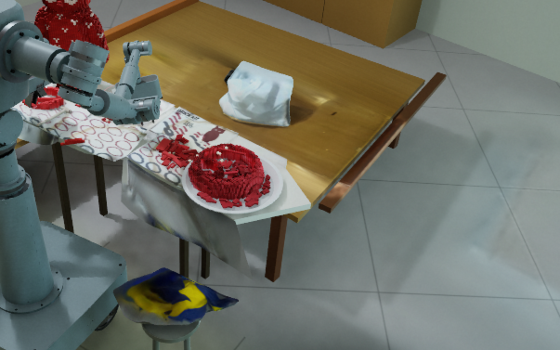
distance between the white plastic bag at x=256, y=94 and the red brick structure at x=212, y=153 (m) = 0.87
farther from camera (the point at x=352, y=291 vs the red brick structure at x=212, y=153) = point at x=352, y=291
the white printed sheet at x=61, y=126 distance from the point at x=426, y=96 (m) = 2.02
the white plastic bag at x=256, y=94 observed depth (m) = 3.15
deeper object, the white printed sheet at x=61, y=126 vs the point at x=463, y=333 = point at x=463, y=333
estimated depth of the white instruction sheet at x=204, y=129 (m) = 2.54
